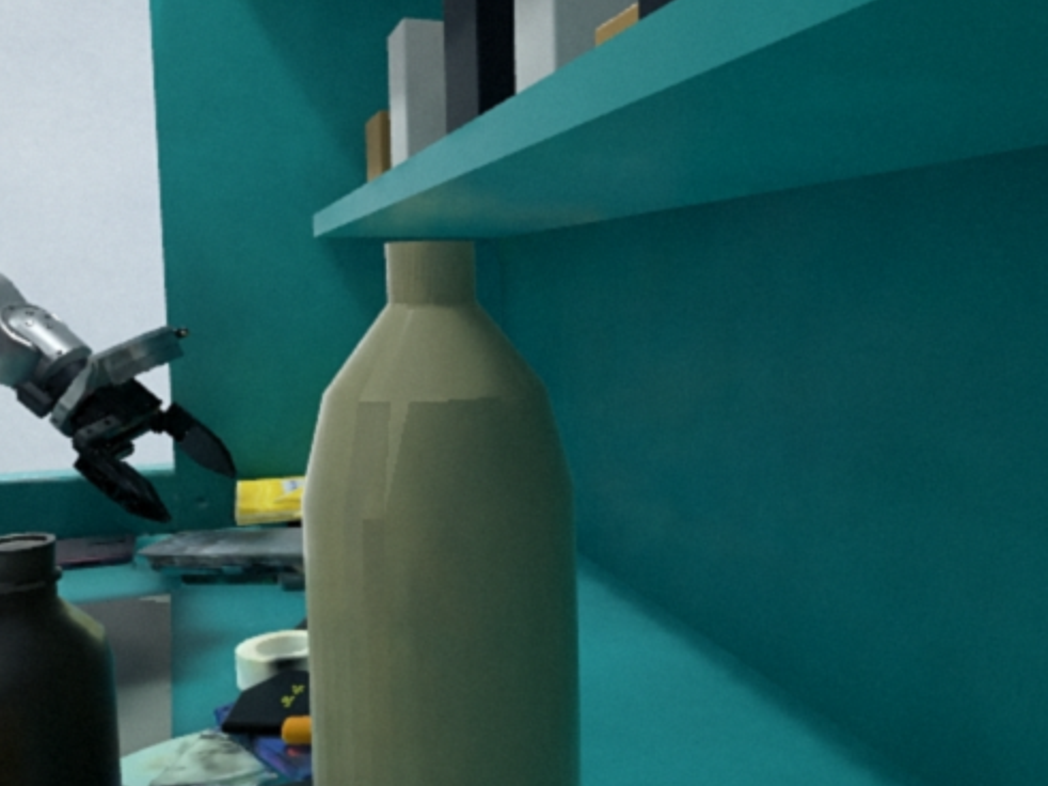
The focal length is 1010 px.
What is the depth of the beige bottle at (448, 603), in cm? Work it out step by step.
True span: about 8.9 cm
Edges: (307, 607), (578, 600)
Span in pixels = sqrt((578 - 307)^2 + (607 - 600)^2) = 271 px
Distance = focal length * true span / span in pixels = 1010 * 8.9 / 271 = 33.2 cm
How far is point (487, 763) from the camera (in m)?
0.32
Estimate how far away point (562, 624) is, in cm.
33.6
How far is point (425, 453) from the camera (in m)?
0.31
